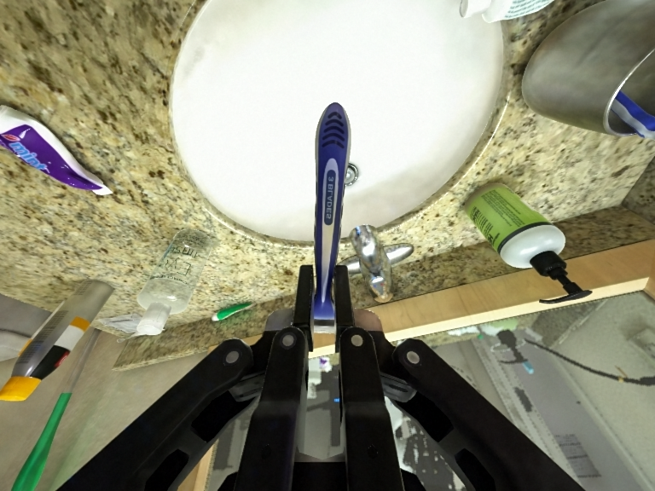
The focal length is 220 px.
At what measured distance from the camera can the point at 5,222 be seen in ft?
1.094

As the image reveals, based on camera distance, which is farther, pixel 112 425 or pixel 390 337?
pixel 112 425

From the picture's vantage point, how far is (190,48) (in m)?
0.250

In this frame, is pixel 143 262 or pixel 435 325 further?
pixel 143 262

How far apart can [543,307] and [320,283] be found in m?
0.410

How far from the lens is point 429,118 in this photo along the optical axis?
37.4 centimetres

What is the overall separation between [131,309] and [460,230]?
743 mm

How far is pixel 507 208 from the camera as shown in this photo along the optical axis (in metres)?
0.300

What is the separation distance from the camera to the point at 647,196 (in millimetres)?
349

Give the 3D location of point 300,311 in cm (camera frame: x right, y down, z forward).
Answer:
(-1.1, 2.7, 9.1)

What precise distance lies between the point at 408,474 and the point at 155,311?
0.322 m

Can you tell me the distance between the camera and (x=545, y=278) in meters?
0.356

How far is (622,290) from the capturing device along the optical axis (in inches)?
12.52

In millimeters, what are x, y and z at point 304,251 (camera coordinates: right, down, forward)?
(-45, 12, 424)

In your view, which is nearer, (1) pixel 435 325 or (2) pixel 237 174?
(1) pixel 435 325

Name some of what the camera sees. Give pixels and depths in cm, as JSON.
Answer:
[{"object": "blue razor", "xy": [333, 127], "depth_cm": 9.9}, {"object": "clear bottle", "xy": [182, 264], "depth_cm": 31.4}, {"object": "green soap bottle", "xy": [507, 234], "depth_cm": 28.6}, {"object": "grey spray can", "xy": [37, 354], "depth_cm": 34.4}, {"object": "metal tap", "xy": [373, 258], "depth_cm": 32.4}]

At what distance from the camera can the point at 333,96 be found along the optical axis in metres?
0.364

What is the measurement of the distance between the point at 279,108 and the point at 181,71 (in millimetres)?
140
